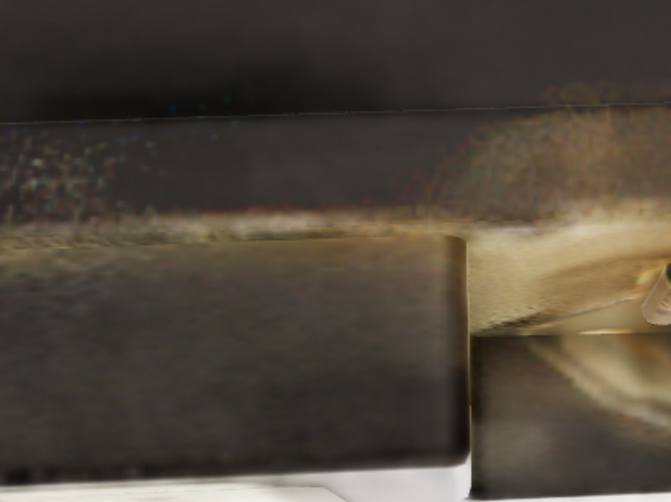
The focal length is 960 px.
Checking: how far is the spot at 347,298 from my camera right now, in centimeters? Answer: 5.4
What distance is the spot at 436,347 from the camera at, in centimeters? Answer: 5.3
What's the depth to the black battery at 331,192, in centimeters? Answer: 5.5
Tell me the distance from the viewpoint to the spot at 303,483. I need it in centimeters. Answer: 5.6
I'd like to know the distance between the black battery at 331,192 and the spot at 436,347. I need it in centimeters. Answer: 1.1
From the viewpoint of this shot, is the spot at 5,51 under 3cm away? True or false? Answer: False
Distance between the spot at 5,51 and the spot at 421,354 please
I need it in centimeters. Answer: 3.1
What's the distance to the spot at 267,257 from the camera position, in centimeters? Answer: 5.6
